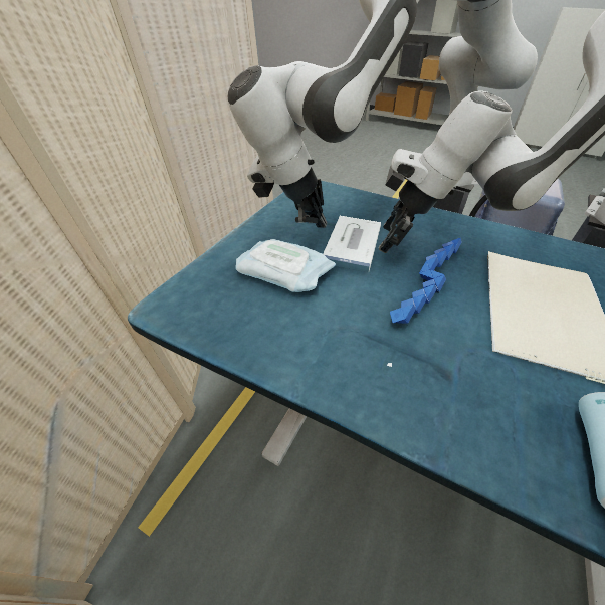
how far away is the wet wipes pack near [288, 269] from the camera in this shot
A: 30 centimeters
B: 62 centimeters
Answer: B
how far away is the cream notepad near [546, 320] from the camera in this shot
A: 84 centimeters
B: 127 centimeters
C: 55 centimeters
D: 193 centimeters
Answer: C
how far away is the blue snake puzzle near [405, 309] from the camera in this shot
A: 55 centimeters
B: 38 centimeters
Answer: A
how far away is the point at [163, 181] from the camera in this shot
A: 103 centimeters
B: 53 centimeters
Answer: A
